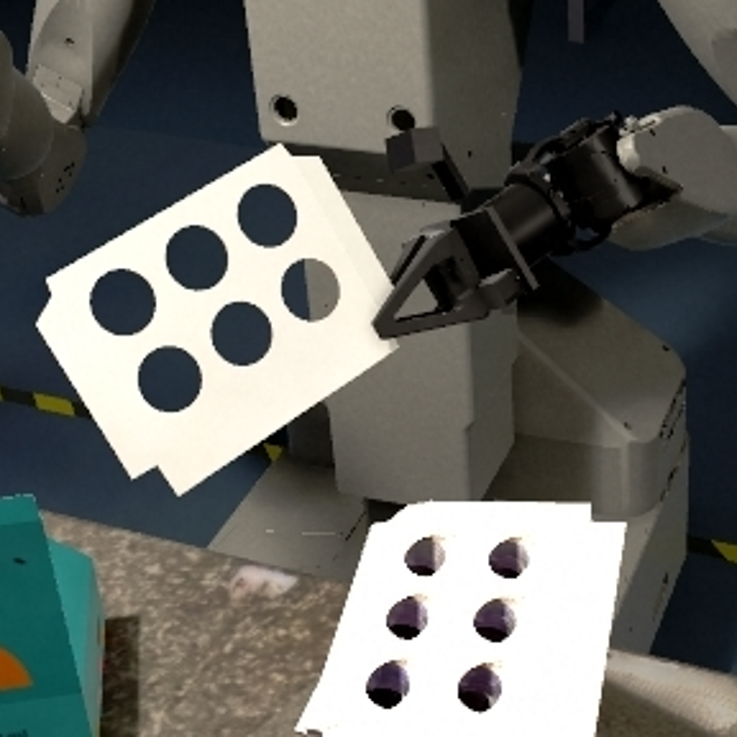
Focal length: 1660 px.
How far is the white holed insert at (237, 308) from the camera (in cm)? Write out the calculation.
Actual size ~ 22.4 cm
Opposite edges: (86, 404), (361, 232)
Size in pixels = sqrt((361 - 86)**2 + (404 - 232)**2) = 324 px
Depth = focal length * actual size / size in pixels = 1660 * 22.4 / 324 = 114.8 cm
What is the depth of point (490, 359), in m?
1.78
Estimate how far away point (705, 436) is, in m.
2.55
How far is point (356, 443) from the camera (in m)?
1.84
